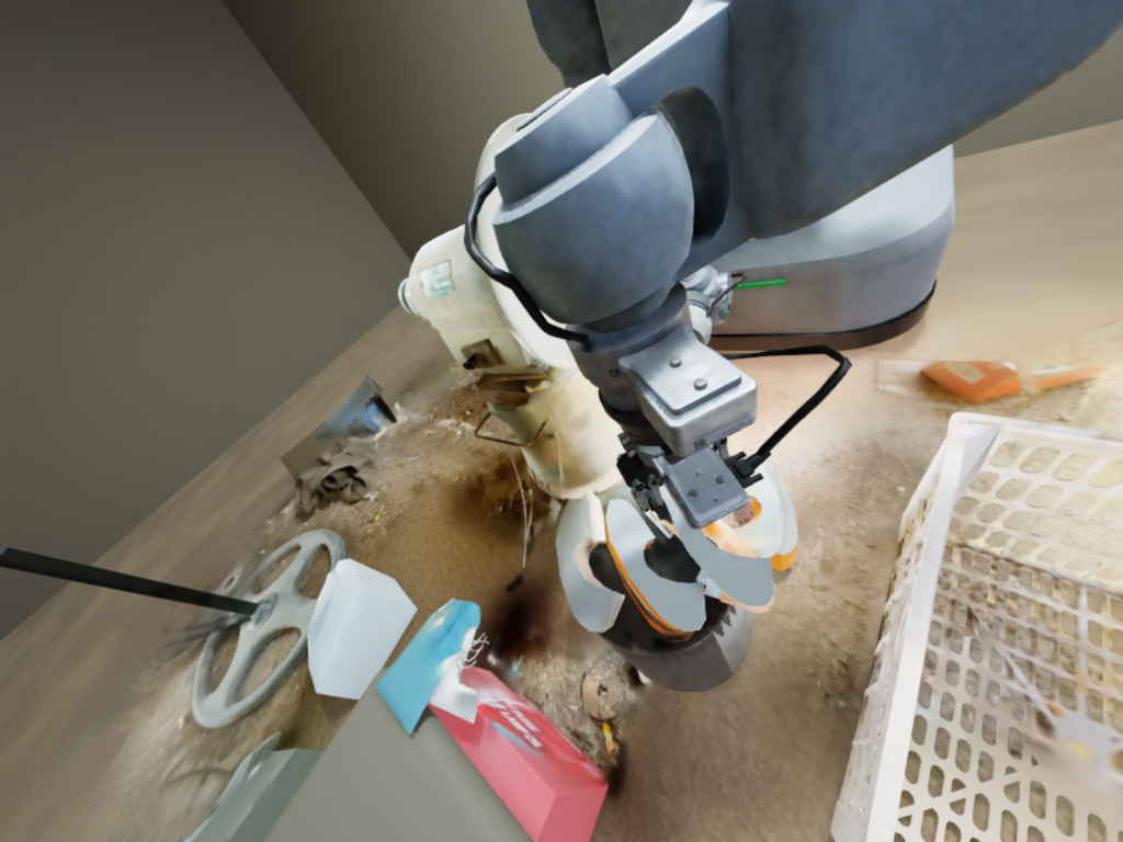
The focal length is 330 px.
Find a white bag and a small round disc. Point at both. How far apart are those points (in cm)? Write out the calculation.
White bag: at (350, 611), depth ~ 62.6 cm
Small round disc: at (599, 693), depth ~ 49.4 cm
Gap in the image plane ~ 45.6 cm
Depth gap = 62.6 - 49.4 = 13.2 cm
Total distance = sqrt(gap in the image plane**2 + depth gap**2) = sqrt(45.6**2 + 13.2**2) = 47.5 cm
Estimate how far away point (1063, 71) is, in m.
0.13
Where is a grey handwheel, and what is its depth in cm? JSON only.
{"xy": [298, 610], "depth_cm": 84.1}
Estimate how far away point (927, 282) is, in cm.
57.9
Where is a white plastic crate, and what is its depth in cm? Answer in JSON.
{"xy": [1080, 743], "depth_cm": 31.2}
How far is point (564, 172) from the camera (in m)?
0.12
